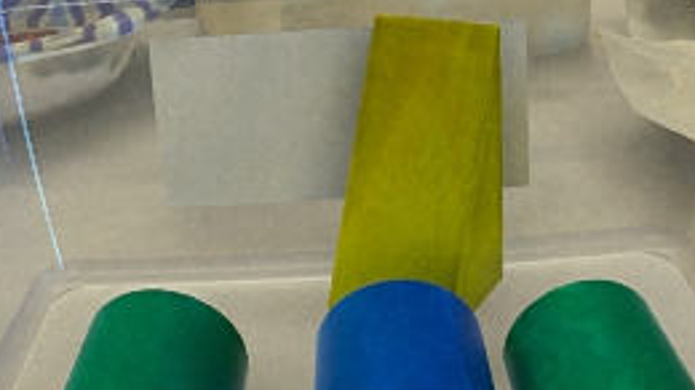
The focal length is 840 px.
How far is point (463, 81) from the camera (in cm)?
16.6
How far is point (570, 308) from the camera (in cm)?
13.3
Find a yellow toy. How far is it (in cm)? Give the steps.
Position in the image: (429, 223)
Endpoints: (350, 161), (502, 164)
Apparent span = √((502 − 350)² + (164 − 161)²) = 152 px
Real span ≈ 3.2 cm
Depth = focal length × real span / apparent span = 840 × 3.2 / 152 = 17.7 cm
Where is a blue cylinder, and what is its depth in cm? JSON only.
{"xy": [396, 356], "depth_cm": 11.7}
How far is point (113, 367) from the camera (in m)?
0.114
